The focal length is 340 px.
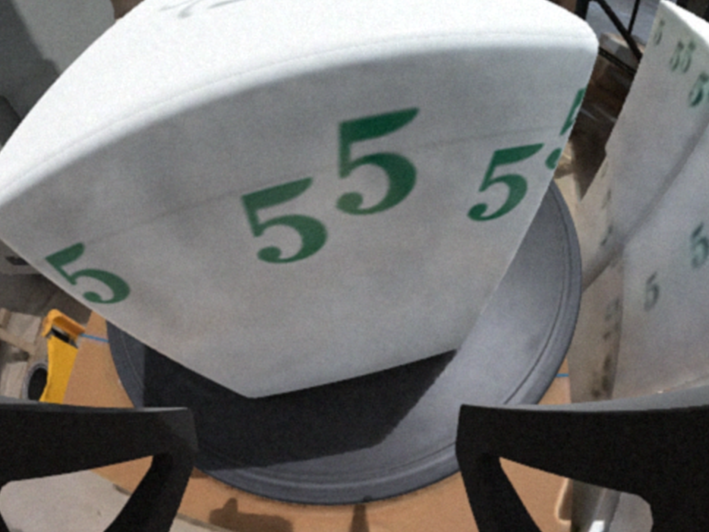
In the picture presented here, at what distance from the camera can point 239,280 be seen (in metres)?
0.080

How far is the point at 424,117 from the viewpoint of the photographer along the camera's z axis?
5.3cm

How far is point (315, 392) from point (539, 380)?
132 millimetres

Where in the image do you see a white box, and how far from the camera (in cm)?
[407,148], 5.8 cm

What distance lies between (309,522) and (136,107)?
0.686 feet

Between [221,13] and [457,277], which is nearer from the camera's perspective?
[221,13]

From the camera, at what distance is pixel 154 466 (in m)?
0.060

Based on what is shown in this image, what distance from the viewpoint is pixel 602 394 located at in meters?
0.197

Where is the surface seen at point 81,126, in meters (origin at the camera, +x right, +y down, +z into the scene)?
(-0.044, -0.022, 0.040)

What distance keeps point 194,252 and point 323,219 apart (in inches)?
1.12

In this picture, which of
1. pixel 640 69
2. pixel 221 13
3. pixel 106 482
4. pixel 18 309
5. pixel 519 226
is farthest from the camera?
pixel 18 309

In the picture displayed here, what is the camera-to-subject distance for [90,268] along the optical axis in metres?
0.061

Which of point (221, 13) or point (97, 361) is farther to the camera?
point (97, 361)

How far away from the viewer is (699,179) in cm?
12.0

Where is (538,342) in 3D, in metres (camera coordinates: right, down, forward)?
(0.114, 0.047, 0.187)

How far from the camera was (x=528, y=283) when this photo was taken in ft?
0.682

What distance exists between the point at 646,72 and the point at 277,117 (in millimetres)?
325

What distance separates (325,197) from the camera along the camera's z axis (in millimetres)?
63
